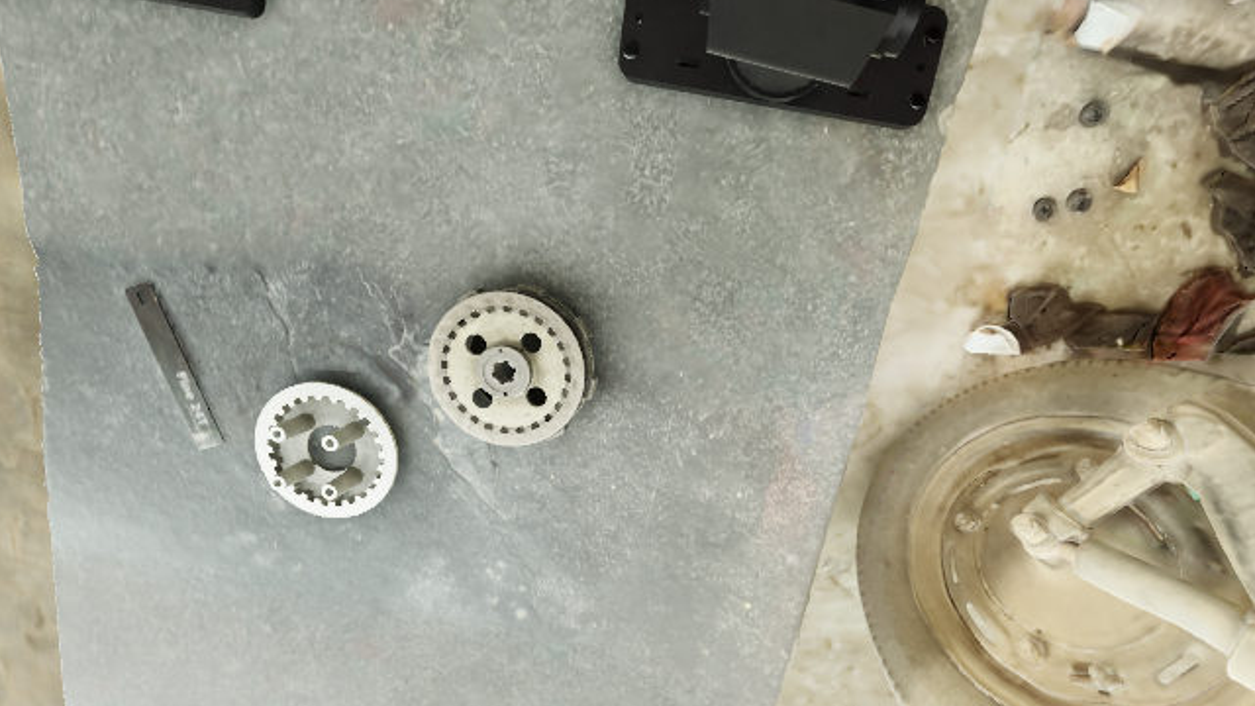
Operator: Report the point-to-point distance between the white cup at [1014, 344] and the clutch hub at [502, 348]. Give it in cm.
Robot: 57.7 cm
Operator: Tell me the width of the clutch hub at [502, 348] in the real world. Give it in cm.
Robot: 8.4 cm
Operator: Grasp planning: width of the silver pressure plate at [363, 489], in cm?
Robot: 11.1 cm
